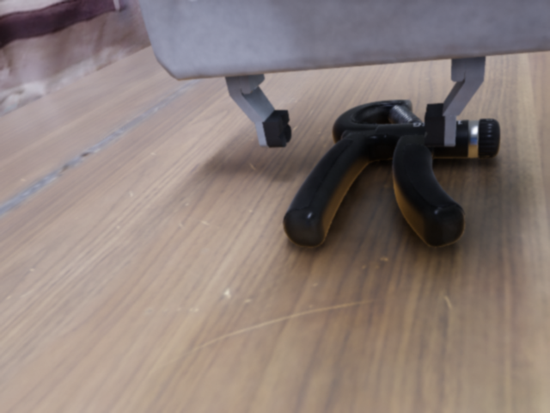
Depth reading at the black grip strengthener at x=347, y=158? Answer in centimeters. Answer in a sentence.

Seen from the camera, the black grip strengthener at x=347, y=158 lies at a depth of 24.9 centimeters.

Roughly how far is the black grip strengthener at x=347, y=158 from the spot at pixel x=467, y=364 in the actual scene? Answer in centimeters. Answer in a sentence.

The spot at pixel x=467, y=364 lies at a distance from the black grip strengthener at x=347, y=158 of about 13.1 centimeters.

For my depth test, please say which of the spot at pixel x=290, y=143 and the spot at pixel x=504, y=330 is the farther object. Answer in a sentence.

Of the spot at pixel x=290, y=143 and the spot at pixel x=504, y=330, the more distant from the viewpoint is the spot at pixel x=290, y=143.

What is the distance between the camera and the spot at pixel x=10, y=244? Answer in centimeters. Answer in a sentence.

The spot at pixel x=10, y=244 lies at roughly 28.5 centimeters from the camera.

Compare the spot at pixel x=485, y=326 with the spot at pixel x=497, y=158: which one is closer to the camera? Answer in a sentence.

Between the spot at pixel x=485, y=326 and the spot at pixel x=497, y=158, the one that comes first in depth is the spot at pixel x=485, y=326.

From the camera, how far is the spot at pixel x=467, y=364? Answer in centimeters. Answer in a sentence.

From the lens, the spot at pixel x=467, y=364 is about 14.8 centimeters away.

